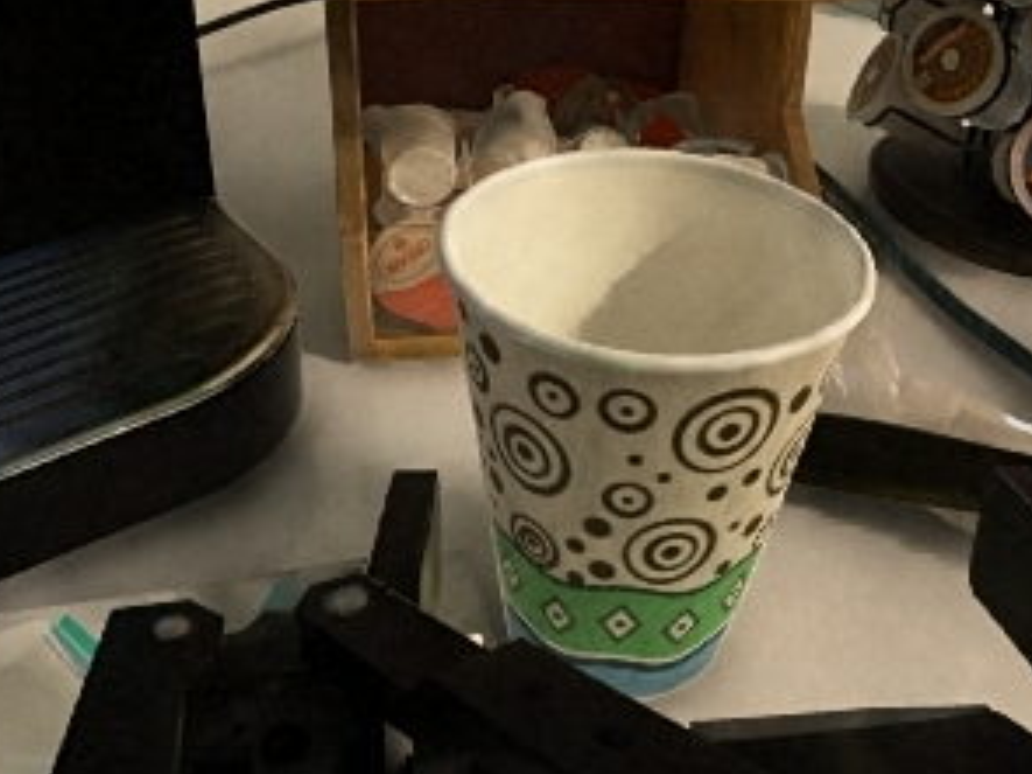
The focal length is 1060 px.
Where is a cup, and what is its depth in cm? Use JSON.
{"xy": [631, 432], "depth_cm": 19.0}
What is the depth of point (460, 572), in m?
0.289
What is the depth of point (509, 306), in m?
0.247
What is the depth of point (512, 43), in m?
0.476
